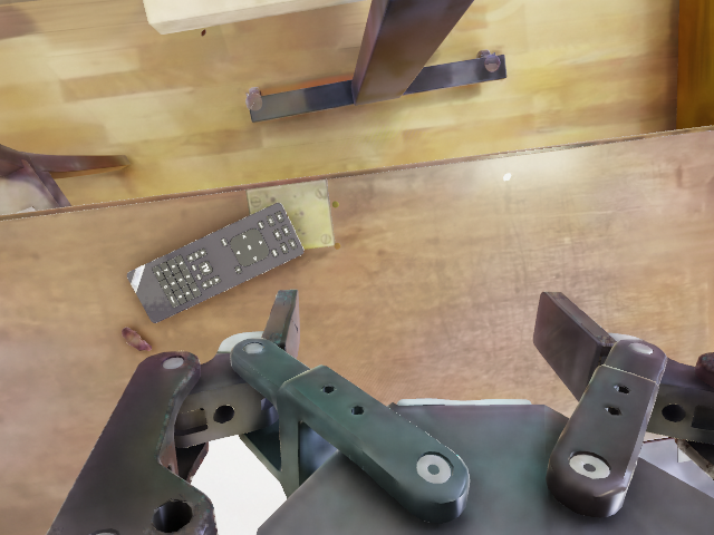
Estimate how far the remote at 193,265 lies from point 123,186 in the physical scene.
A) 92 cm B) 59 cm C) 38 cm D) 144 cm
A

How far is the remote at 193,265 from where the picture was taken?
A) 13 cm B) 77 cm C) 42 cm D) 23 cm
C

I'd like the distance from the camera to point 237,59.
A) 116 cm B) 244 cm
A

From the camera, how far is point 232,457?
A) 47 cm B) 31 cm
A

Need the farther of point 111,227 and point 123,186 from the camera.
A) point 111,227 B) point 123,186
B

